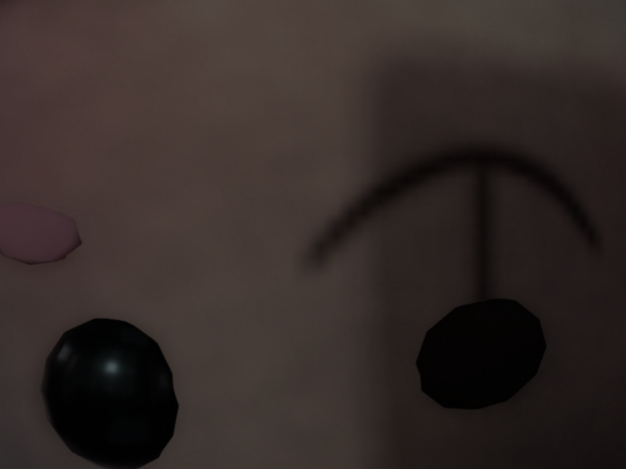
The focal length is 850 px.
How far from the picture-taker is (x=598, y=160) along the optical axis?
78 millimetres

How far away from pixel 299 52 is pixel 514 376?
0.107 ft

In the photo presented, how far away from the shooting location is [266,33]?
0.07 metres

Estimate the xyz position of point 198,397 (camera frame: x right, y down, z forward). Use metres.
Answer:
(-0.009, 0.013, 0.069)

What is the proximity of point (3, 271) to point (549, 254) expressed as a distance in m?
0.05

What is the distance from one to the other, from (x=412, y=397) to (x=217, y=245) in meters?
0.02

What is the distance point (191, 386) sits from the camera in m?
0.07

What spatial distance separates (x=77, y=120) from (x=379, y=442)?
0.117 ft

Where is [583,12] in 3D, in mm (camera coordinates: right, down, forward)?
(25, -21, 79)

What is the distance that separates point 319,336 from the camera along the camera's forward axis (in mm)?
67

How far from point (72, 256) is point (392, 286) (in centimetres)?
2.6

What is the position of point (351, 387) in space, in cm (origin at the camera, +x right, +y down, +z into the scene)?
(0.3, 1.2, 6.9)

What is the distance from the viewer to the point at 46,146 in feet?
0.22

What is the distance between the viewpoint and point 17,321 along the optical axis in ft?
0.24

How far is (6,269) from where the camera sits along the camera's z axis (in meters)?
0.07

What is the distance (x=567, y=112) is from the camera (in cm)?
7.5

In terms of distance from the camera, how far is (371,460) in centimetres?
7.1
